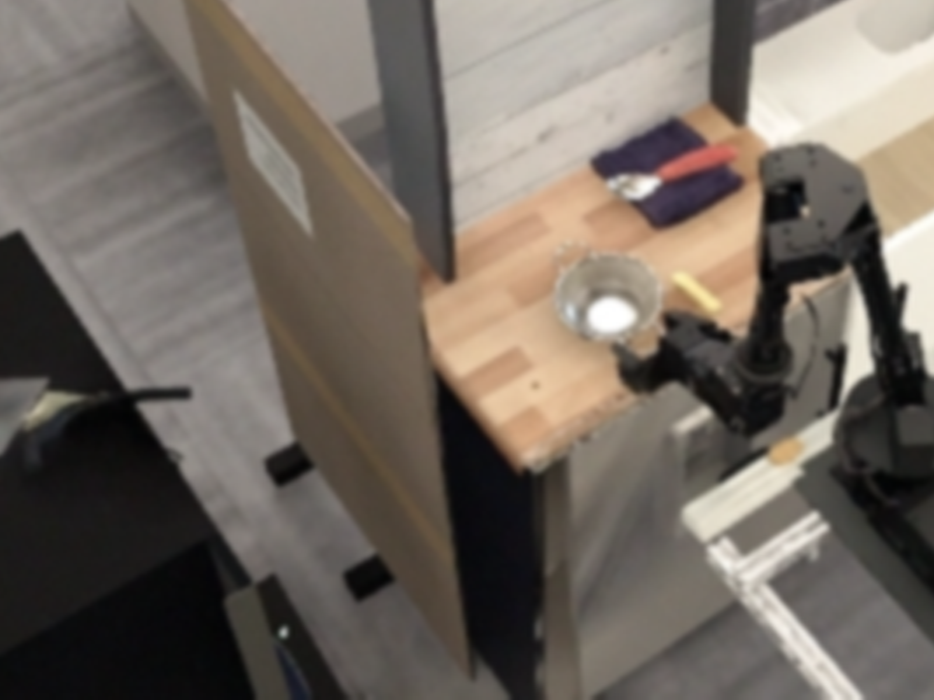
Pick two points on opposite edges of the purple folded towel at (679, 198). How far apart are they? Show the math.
Actual size ≈ 10.1 cm
Endpoints: (645, 216), (735, 171)
Size in the image = sqrt((735 - 645)^2 + (216 - 171)^2) = 101 px
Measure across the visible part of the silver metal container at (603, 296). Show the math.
Actual size ≈ 9.5 cm
Endpoints: (556, 282), (657, 313)
Size in the image = sqrt((657 - 556)^2 + (313 - 282)^2) = 106 px
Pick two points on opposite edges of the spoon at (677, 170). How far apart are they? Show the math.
Actual size ≈ 12.9 cm
Endpoints: (612, 192), (737, 152)
Size in the image = sqrt((737 - 612)^2 + (192 - 152)^2) = 131 px
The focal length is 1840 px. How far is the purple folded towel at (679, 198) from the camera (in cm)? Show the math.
Distance = focal length * actual size / size in the image = 1840 * 10.1 / 101 = 184.0 cm
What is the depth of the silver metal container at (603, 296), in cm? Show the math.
Distance = focal length * actual size / size in the image = 1840 * 9.5 / 106 = 164.9 cm
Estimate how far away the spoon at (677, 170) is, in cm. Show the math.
Distance = focal length * actual size / size in the image = 1840 * 12.9 / 131 = 181.2 cm
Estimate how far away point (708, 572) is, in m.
2.02
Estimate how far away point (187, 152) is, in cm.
256.5
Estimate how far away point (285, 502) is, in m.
2.21
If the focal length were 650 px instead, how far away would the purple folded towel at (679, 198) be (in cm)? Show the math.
Distance = focal length * actual size / size in the image = 650 * 10.1 / 101 = 65.0 cm
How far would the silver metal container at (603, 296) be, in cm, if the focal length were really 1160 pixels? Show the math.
Distance = focal length * actual size / size in the image = 1160 * 9.5 / 106 = 104.0 cm
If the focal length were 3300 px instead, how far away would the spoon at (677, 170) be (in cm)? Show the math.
Distance = focal length * actual size / size in the image = 3300 * 12.9 / 131 = 325.0 cm
